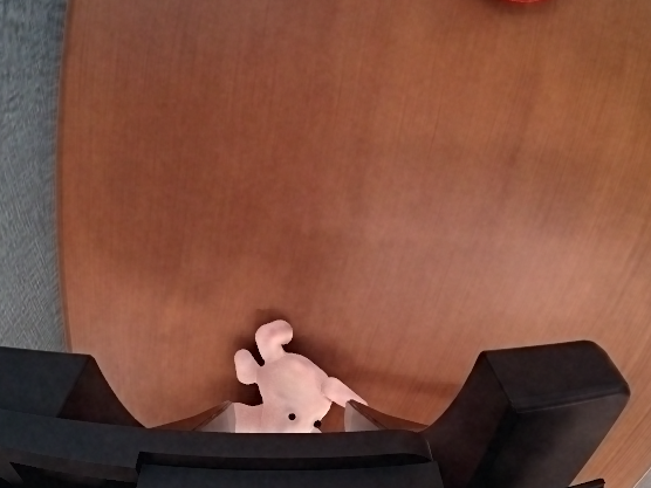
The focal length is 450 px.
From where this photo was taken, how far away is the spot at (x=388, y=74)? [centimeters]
about 14.8 centimeters
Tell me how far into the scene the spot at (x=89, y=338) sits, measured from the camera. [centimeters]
about 19.8 centimeters
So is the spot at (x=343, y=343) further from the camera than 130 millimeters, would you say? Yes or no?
yes
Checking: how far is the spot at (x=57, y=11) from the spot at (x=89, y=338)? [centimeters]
about 15.2 centimeters
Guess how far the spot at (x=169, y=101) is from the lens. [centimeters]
about 15.2 centimeters
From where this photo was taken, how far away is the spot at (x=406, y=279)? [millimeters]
about 181 millimeters
